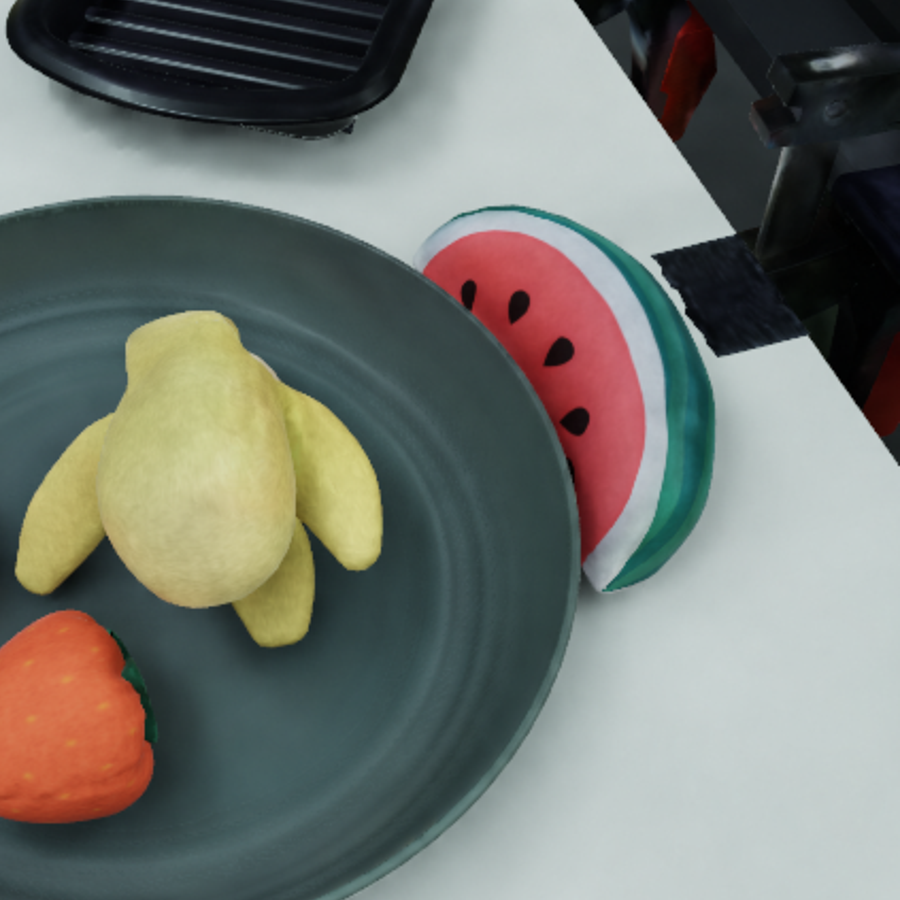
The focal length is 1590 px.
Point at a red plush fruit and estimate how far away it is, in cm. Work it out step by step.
Pixel: (79, 762)
Endpoints: (55, 612), (55, 823)
Size in pixels = 823 - 612 = 211 px
Actual size ~ 5.1 cm
Depth = focal length * actual size / size in pixels = 1590 * 5.1 / 211 = 38.4 cm
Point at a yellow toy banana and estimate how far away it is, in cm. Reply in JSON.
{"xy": [184, 439], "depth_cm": 38.5}
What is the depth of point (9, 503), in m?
0.483
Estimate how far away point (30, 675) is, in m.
0.388
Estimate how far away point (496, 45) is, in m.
0.634
